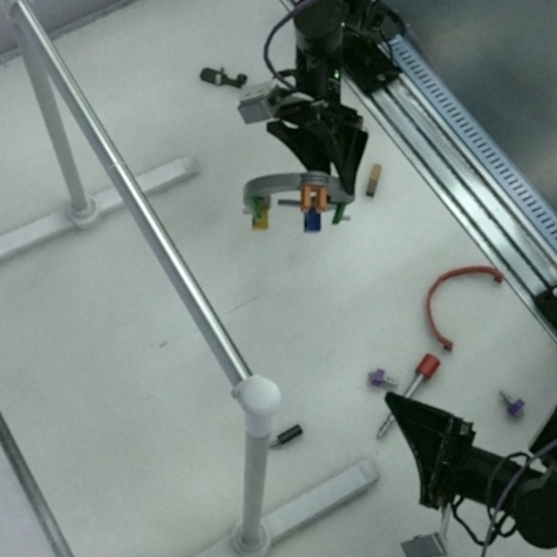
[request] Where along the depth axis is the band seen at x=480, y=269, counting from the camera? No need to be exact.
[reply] 134 centimetres
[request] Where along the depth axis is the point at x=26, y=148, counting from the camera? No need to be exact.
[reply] 140 centimetres
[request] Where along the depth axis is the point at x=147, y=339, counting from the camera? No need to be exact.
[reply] 129 centimetres
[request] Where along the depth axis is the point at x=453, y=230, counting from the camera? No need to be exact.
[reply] 138 centimetres
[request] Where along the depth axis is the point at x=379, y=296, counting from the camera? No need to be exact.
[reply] 134 centimetres
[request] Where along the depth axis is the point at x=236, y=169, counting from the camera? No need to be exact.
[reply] 141 centimetres
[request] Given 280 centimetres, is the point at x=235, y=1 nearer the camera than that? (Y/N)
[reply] Y
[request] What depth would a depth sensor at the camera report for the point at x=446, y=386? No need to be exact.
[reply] 129 centimetres
